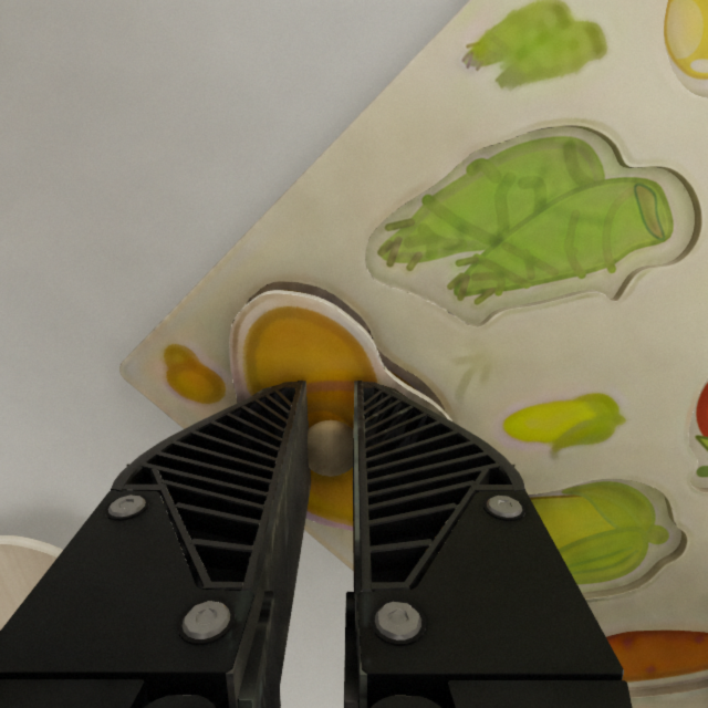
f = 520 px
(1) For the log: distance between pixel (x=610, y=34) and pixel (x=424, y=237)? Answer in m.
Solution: ~0.057 meters
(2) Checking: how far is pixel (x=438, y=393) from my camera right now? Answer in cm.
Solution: ~13.9 centimeters
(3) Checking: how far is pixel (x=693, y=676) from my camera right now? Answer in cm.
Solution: ~17.6 centimeters
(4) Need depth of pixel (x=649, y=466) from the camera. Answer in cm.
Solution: ~14.6 centimeters
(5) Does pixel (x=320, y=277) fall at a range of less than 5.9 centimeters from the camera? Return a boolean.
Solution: false
